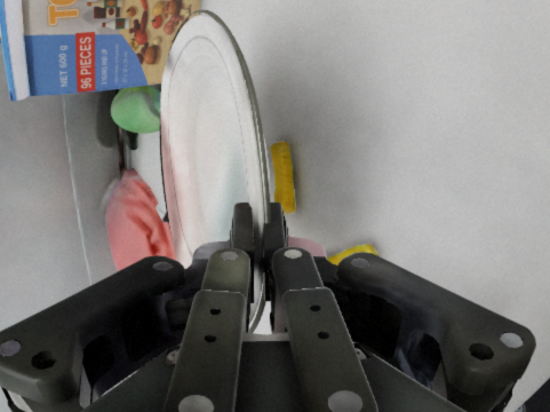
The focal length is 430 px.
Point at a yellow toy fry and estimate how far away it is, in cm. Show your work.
Pixel: (281, 189)
Edges: (279, 141), (285, 213)
Apparent size = √((285 − 279)² + (213 − 141)²) = 72 px
Real size ≈ 5.2 cm
Distance from the camera = focal length × real size ÷ apparent size = 430 × 5.2 ÷ 72 = 31.1 cm
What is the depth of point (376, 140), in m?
0.228
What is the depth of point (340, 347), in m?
0.078
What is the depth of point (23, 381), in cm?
7.1
